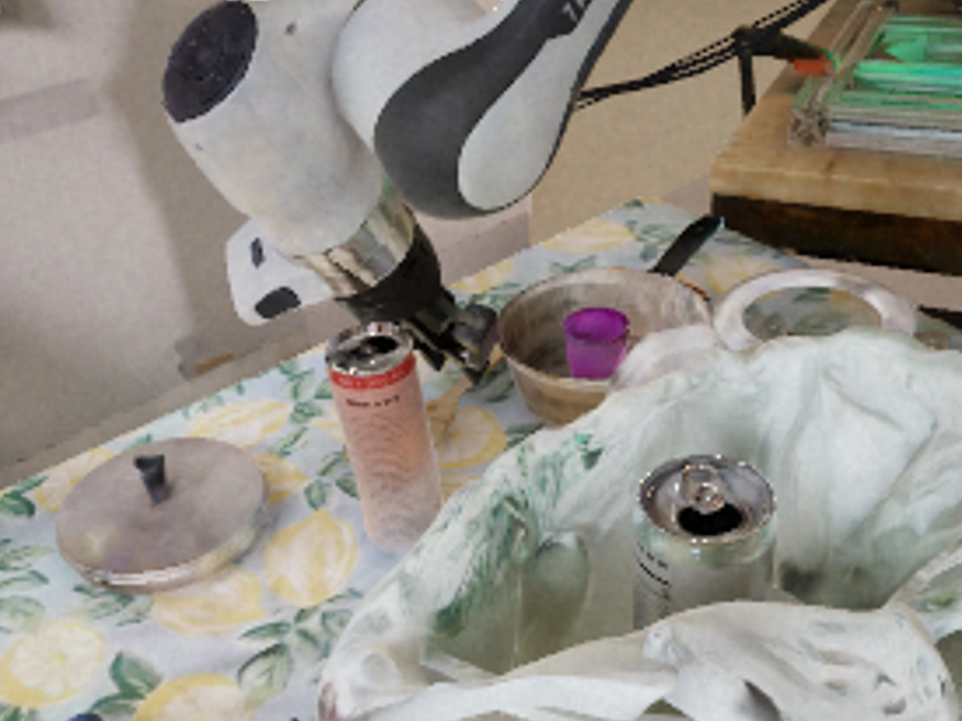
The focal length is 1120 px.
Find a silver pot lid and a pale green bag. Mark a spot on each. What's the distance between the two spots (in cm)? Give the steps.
Silver pot lid: pixel (152, 533), depth ≈ 77.7 cm
Pale green bag: pixel (876, 512), depth ≈ 47.9 cm
Gap across the image ≈ 38.0 cm
Depth gap = 77.7 - 47.9 = 29.8 cm
Distance = √(gap across the image² + depth gap²) = √(38.0² + 29.8²) = 48.3 cm
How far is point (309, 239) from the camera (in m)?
0.68
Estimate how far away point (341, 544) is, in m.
0.78
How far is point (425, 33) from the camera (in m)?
0.57
